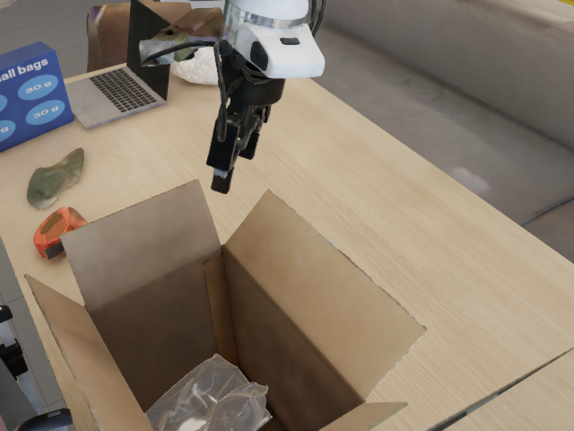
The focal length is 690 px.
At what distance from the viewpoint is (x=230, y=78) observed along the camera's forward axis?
2.461ft

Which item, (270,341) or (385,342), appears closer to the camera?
(385,342)

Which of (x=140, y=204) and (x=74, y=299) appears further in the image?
(x=74, y=299)

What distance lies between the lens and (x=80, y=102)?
74.31 inches

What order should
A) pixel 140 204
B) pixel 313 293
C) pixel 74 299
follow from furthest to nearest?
pixel 74 299, pixel 140 204, pixel 313 293

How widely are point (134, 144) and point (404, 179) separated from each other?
0.670 metres

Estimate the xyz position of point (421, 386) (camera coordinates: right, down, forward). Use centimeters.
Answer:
(21.1, 26.7, 108.6)

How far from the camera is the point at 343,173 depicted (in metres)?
1.573

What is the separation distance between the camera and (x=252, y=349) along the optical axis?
3.376 ft

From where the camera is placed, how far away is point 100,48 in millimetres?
2572

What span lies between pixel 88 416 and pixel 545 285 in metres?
0.816

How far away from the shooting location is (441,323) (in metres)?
1.190

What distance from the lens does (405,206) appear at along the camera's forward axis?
1461mm

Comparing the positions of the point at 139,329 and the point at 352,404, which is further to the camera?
the point at 139,329

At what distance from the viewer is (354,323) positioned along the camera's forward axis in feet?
2.604

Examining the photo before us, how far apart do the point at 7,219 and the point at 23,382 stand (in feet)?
1.647

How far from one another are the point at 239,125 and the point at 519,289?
728 millimetres

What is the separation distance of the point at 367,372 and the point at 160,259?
33.0 cm

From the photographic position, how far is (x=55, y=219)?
1424mm

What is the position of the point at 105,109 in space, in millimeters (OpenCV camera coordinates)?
(-483, -280, 1847)

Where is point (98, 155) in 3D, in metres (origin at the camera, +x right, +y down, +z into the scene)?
(-0.459, -0.145, 1.689)

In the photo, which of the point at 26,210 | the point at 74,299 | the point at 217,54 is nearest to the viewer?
the point at 217,54

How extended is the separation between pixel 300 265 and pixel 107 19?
196.4 cm
